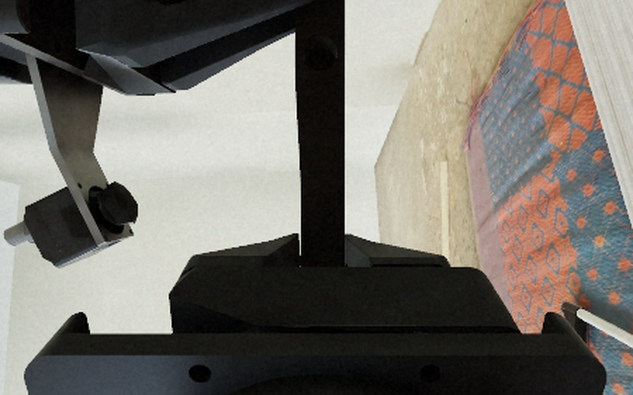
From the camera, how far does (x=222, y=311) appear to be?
9.3 cm

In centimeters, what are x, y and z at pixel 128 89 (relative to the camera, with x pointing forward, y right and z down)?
(20.5, -8.3, -4.8)

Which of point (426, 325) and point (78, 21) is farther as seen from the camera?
point (78, 21)

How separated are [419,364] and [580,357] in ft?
0.090

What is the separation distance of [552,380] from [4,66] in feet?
0.657

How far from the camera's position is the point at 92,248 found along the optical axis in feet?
0.554

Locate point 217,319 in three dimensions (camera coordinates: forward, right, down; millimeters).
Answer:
(94, -20, 25)

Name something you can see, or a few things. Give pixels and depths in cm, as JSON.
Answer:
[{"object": "long white rod", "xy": [614, 127], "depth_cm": 59.3}, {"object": "black crossbar", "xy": [329, 27], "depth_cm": 16.6}]

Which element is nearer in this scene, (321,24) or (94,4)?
(94,4)

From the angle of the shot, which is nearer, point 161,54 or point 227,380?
point 227,380

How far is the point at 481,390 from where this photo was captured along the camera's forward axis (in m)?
0.080

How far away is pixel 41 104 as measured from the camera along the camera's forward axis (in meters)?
0.162

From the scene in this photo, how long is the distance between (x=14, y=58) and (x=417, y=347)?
0.587 feet

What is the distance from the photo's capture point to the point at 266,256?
108 millimetres

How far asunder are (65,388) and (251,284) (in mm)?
38

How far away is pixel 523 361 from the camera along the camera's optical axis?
0.078 meters

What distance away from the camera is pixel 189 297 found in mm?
96

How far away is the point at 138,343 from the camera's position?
81mm
